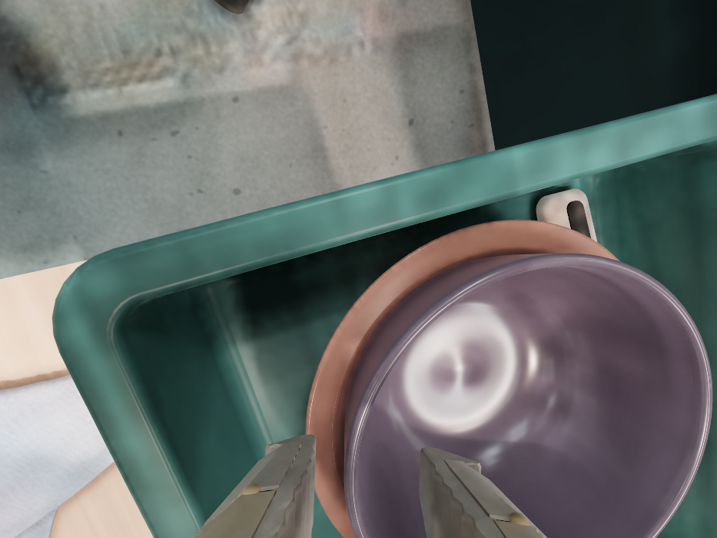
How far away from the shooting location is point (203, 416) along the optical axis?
13.0cm

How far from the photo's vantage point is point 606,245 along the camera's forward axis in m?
0.210

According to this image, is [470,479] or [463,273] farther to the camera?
[463,273]

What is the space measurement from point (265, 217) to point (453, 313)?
0.382ft

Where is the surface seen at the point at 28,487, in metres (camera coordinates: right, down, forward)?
(-0.152, 0.100, 0.155)

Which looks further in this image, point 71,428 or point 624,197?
point 624,197

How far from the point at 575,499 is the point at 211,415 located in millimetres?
171

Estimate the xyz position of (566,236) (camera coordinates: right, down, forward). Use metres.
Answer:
(0.084, -0.013, 0.140)

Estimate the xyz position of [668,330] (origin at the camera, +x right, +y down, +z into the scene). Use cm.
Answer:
(11.7, 2.4, 13.0)

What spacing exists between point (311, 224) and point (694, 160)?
181 mm

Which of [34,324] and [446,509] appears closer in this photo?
[446,509]

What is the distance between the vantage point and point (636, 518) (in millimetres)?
141

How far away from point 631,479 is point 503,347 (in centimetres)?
7.5

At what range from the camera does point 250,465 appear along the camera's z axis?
166 mm

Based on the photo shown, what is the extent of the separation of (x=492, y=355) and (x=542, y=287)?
0.047 m

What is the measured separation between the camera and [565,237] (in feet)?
0.459

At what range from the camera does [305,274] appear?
0.176m

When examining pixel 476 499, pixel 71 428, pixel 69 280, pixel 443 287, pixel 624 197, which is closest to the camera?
pixel 476 499

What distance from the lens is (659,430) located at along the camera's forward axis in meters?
0.145

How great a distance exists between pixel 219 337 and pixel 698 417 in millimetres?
205

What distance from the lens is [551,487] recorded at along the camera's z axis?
0.168m

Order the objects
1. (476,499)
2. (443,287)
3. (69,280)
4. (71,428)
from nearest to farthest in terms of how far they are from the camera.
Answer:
(476,499), (69,280), (443,287), (71,428)

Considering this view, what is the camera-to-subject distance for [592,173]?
11.9 centimetres
